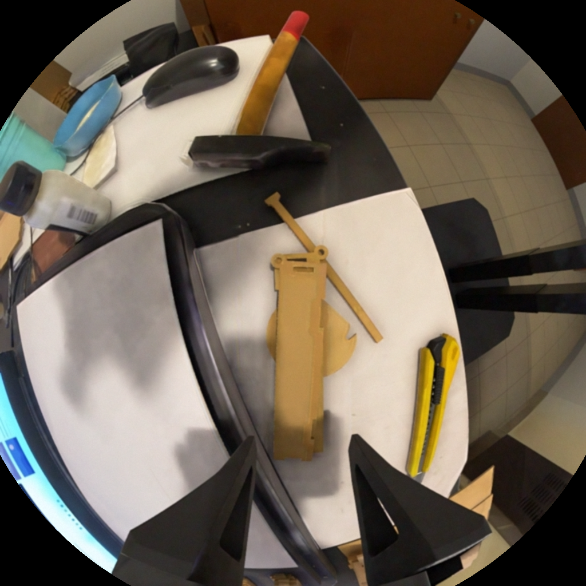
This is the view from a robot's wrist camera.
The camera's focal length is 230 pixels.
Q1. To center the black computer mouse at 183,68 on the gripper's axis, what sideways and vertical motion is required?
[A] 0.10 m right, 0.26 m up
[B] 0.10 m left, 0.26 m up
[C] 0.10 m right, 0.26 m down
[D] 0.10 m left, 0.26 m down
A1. [B]

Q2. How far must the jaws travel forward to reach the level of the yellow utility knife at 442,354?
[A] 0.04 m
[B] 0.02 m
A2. [A]

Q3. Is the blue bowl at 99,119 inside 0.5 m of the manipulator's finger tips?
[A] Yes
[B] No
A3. [A]

